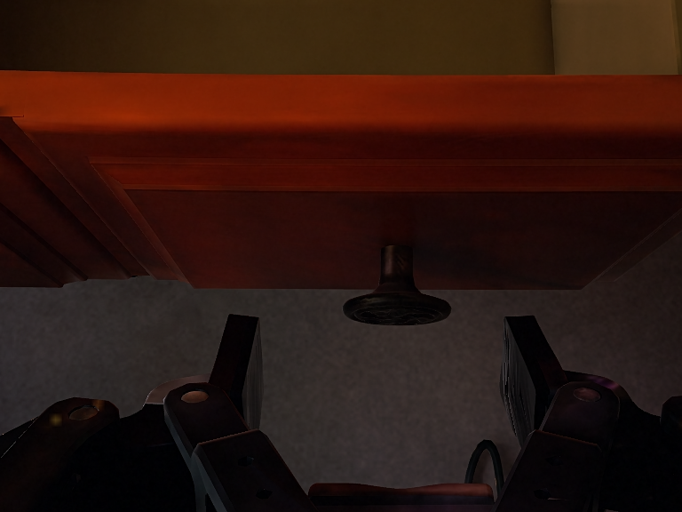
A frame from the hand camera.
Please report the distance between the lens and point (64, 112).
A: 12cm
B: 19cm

B

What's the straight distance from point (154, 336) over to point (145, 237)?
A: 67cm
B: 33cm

A

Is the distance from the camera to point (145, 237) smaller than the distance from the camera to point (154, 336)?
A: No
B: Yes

B

